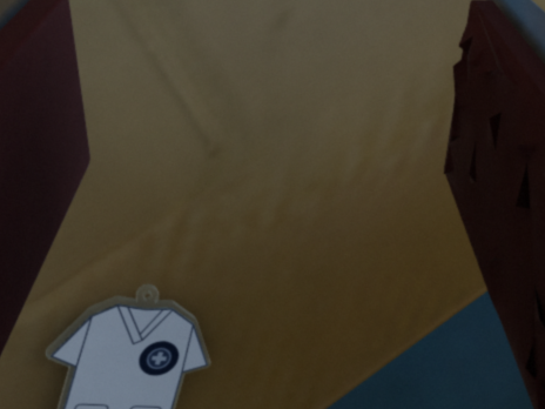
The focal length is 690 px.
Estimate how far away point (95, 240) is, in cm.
19.8
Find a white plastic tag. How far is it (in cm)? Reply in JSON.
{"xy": [123, 373], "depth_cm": 21.1}
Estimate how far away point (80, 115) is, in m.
0.078
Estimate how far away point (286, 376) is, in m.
0.237
